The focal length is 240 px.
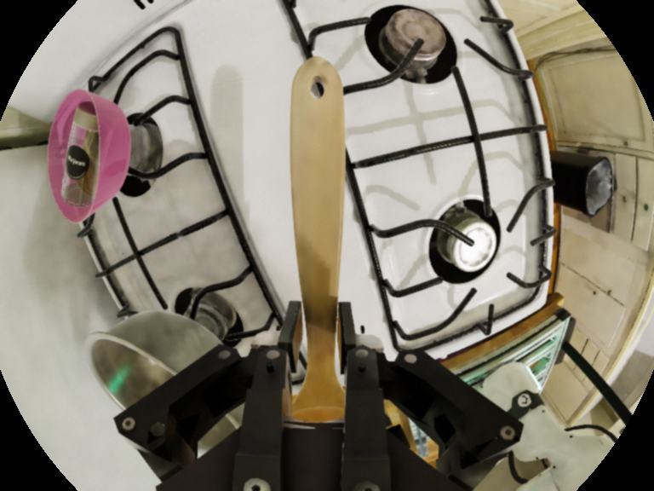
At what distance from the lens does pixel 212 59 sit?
0.516ft

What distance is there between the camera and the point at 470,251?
22.9 cm

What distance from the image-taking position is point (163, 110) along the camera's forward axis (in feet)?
0.629

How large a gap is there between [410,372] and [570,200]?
1.322 metres

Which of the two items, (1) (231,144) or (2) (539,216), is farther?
(2) (539,216)

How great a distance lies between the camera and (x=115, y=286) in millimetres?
238

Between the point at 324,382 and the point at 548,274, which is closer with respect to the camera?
the point at 324,382

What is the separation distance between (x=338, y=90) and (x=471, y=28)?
0.818 ft

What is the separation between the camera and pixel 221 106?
174 mm

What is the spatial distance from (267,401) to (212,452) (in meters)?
0.025

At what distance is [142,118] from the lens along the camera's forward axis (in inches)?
5.81

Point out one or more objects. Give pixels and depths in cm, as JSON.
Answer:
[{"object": "wooden spatula", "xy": [326, 207], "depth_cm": 10.9}, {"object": "burner grate", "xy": [450, 142], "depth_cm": 16.5}, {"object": "cabinet door", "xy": [590, 304], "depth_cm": 89.0}]

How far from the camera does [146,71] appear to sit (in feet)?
0.564

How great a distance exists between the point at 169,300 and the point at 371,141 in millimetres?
310

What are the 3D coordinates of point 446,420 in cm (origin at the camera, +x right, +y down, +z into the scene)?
(4.7, 6.8, 6.8)

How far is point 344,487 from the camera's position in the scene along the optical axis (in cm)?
3.5

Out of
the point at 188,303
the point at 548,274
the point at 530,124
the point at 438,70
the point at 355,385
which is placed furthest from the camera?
the point at 188,303

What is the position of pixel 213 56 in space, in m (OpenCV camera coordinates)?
(-0.105, -0.174, 0.156)
